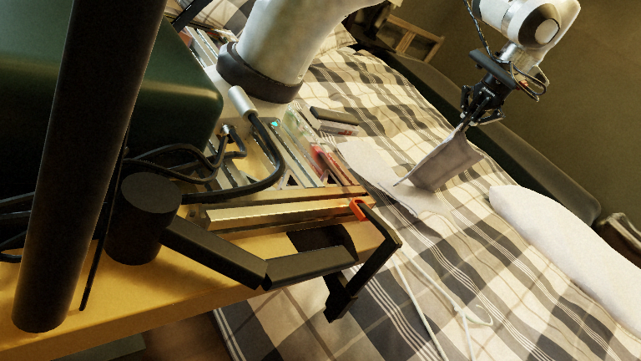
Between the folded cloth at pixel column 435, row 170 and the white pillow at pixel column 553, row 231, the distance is 21.6 inches.
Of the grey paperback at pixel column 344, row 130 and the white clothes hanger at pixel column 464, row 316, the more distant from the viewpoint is the grey paperback.
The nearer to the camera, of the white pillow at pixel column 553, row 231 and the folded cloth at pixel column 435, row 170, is the folded cloth.
